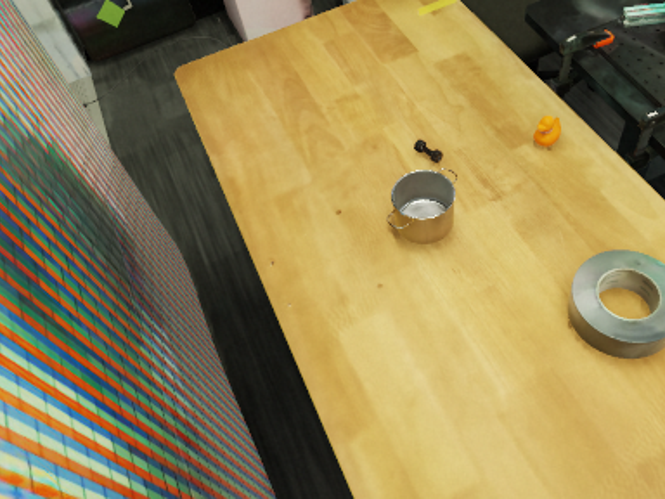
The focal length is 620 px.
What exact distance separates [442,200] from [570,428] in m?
0.39

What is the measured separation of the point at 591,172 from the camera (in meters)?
0.96

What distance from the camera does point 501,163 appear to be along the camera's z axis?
1.00 meters

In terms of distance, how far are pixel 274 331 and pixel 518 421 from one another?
41.83 inches

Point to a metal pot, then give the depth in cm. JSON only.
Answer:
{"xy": [413, 191], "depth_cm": 96.7}

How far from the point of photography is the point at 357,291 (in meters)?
0.91

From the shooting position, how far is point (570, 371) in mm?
784

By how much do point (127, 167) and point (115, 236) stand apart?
42.68 inches

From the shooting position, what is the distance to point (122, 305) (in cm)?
104.1

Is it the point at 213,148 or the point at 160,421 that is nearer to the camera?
the point at 160,421

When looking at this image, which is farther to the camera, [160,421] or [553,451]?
[160,421]

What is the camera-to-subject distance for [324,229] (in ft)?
3.23

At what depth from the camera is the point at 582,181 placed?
37.70 inches

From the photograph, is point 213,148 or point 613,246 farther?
point 213,148

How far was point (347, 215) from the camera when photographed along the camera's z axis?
39.16 inches

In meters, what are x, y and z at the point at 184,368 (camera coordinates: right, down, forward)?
(-0.293, 0.236, 1.249)

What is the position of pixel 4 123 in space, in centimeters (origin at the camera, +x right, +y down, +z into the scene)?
(-46.6, -17.9, 90.8)

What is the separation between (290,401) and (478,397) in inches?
35.70
